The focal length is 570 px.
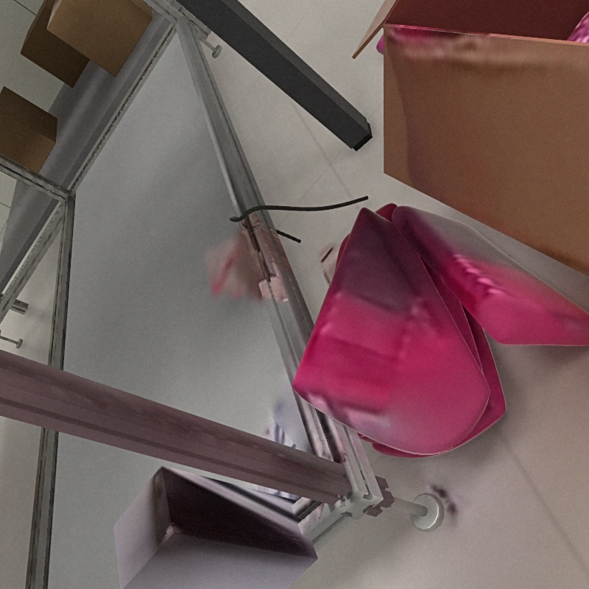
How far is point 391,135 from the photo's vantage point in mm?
676

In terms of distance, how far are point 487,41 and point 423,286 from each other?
0.266 metres

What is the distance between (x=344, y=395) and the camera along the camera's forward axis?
58.1cm

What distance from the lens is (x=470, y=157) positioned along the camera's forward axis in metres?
0.546

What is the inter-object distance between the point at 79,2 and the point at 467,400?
2.214 meters

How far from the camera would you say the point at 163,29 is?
2.136 meters

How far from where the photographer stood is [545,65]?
16.80 inches

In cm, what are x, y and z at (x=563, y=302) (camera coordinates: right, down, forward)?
(28.0, 1.0, 57.7)

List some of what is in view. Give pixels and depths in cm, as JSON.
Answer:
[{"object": "pink bag", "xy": [496, 308], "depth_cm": 54.1}]

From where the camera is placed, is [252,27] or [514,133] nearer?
[514,133]

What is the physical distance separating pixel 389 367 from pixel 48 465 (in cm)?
93.4

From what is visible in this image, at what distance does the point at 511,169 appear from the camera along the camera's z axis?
49.6 cm

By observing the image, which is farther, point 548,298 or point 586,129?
point 548,298

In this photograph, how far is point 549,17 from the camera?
705 millimetres

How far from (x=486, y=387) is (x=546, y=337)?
75 millimetres

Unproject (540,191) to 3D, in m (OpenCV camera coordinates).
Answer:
(0.204, -0.083, 0.469)

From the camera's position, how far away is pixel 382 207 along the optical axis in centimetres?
78.4

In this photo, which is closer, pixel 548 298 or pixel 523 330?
pixel 523 330
